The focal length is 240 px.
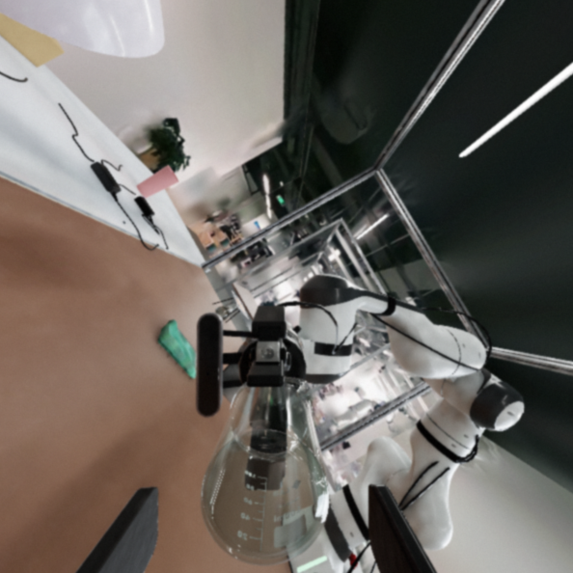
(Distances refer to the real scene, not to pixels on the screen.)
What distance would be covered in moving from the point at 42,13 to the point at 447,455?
0.867 meters

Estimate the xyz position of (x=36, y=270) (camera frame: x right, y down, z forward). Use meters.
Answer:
(-0.381, -0.025, 0.351)

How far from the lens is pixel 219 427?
23.52 inches

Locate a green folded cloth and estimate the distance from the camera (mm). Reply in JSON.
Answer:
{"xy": [173, 344], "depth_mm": 558}

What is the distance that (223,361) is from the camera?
12.10 inches

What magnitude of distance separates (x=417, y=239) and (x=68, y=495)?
1609mm

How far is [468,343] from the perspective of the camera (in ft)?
1.563

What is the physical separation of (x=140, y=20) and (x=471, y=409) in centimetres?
72.3

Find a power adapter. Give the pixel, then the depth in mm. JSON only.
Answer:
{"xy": [102, 170], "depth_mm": 716}

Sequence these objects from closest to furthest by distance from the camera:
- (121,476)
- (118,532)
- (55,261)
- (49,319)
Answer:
(118,532), (121,476), (49,319), (55,261)

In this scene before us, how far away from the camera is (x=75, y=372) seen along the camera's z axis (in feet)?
1.057

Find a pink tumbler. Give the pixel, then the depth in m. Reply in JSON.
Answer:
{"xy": [158, 185], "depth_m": 1.041}

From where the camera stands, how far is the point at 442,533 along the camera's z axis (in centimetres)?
51.6

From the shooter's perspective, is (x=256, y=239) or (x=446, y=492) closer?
(x=446, y=492)

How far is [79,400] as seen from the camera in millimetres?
306

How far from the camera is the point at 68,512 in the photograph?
234 millimetres

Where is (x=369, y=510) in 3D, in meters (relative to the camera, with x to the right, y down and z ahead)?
(0.029, 0.078, 0.082)

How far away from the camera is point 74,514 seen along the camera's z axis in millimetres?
239

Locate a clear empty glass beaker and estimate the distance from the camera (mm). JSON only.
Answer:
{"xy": [256, 518], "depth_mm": 86}

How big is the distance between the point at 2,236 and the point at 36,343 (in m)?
0.171

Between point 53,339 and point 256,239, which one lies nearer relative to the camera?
point 53,339
